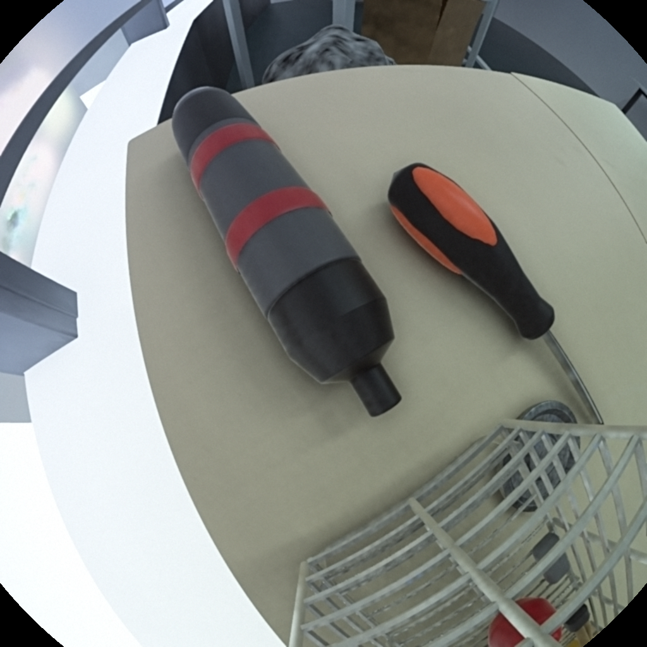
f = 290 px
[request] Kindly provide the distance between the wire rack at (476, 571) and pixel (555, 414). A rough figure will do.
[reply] 4 in
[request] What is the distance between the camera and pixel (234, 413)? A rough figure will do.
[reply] 4 in
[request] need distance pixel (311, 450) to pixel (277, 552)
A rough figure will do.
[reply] 2 in
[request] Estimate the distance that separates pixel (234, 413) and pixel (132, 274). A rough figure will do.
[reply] 3 in
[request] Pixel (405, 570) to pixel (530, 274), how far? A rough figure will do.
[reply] 6 in
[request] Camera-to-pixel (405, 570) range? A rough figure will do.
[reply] 4 in
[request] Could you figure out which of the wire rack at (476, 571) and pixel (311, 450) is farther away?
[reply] Pixel (311, 450)
